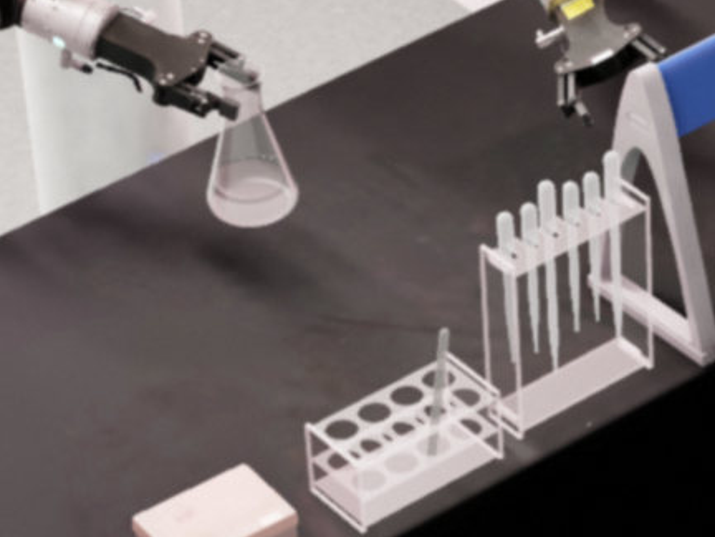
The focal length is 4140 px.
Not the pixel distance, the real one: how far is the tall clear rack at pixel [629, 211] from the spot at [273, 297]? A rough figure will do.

approx. 0.4 m

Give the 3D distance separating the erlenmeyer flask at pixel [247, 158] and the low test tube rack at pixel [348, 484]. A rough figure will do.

approx. 0.4 m

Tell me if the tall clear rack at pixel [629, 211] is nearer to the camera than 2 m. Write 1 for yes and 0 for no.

0

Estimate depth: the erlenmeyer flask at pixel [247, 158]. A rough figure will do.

approx. 3.8 m

